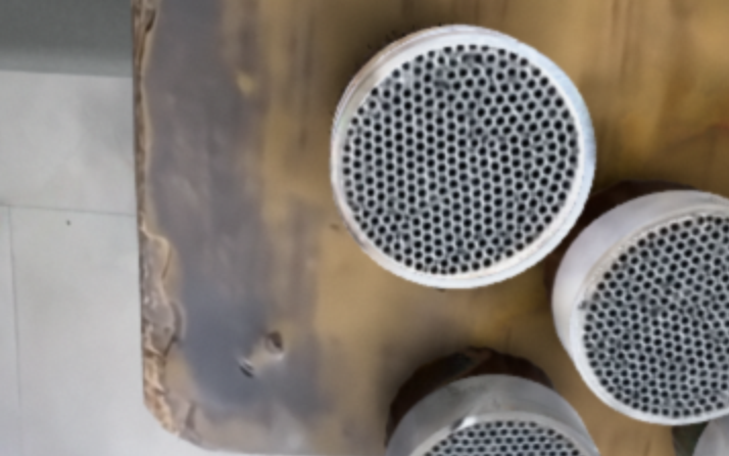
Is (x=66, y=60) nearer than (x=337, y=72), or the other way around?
(x=337, y=72)

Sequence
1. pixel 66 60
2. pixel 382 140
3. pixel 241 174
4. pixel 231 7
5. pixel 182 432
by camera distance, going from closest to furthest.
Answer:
pixel 382 140 < pixel 231 7 < pixel 241 174 < pixel 182 432 < pixel 66 60

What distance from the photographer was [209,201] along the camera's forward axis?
300mm

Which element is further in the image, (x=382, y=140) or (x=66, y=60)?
(x=66, y=60)

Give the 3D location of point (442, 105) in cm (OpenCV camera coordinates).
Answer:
(2.4, -3.8, 24.0)

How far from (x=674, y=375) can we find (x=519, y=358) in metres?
0.064

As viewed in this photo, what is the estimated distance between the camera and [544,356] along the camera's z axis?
33.2cm

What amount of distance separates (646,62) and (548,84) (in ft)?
0.234

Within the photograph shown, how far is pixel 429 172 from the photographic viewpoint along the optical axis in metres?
0.248

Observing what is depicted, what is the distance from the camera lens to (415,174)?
0.248m

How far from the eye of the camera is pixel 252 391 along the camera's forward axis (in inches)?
13.04

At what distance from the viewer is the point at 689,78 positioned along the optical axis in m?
0.292

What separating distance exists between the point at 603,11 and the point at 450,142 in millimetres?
88

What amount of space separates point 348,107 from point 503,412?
0.125 metres

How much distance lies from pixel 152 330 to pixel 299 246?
0.239 ft

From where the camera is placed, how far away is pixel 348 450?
0.344 meters

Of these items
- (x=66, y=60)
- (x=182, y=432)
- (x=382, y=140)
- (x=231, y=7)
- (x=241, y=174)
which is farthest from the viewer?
(x=66, y=60)

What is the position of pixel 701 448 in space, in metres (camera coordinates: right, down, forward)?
(0.133, 0.087, 0.313)

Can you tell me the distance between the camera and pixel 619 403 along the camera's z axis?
0.932 feet

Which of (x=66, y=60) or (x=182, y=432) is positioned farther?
(x=66, y=60)

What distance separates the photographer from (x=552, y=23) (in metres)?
0.282

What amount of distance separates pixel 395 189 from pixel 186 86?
0.307 feet

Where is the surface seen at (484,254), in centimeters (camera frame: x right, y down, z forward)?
(4.0, 0.9, 25.9)
